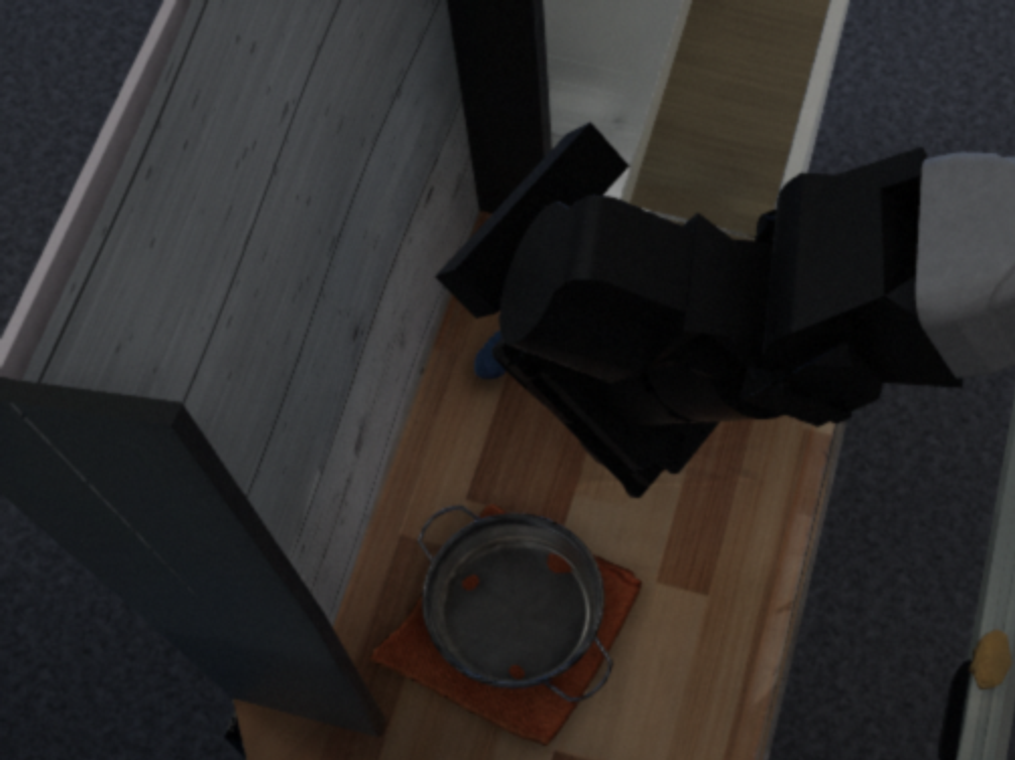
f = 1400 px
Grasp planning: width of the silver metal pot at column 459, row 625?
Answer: Edge to edge, the silver metal pot at column 459, row 625 spans 3.9 in.
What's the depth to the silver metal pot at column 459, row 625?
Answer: Measured from the camera, the silver metal pot at column 459, row 625 is 30.8 in away.
